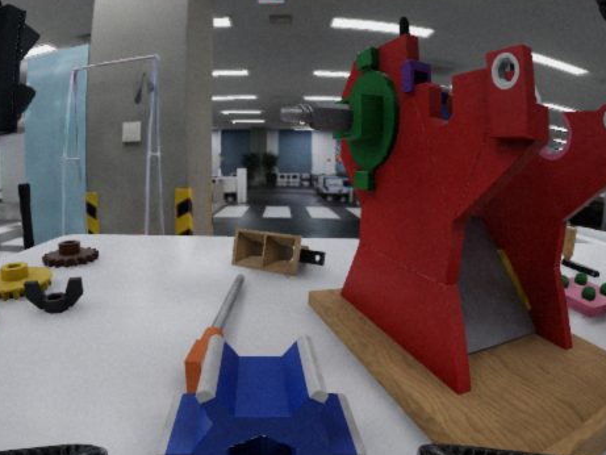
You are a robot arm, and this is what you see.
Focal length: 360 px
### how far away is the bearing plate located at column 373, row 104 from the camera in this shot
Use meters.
0.226 m

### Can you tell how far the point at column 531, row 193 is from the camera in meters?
0.239 m

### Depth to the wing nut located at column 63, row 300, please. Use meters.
0.266 m

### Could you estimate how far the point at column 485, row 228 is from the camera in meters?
0.286 m

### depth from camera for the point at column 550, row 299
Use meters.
0.221 m

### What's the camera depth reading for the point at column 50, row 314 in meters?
0.257 m

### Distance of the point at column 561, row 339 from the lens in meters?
0.207 m

